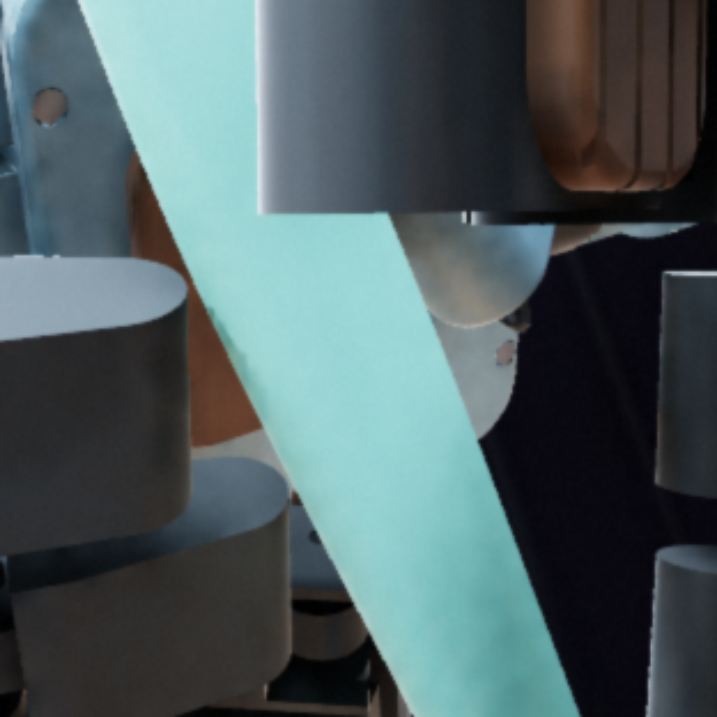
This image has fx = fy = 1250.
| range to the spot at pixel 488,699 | 4 in |
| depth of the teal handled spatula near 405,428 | 4 in |
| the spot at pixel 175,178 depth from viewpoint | 4 in |
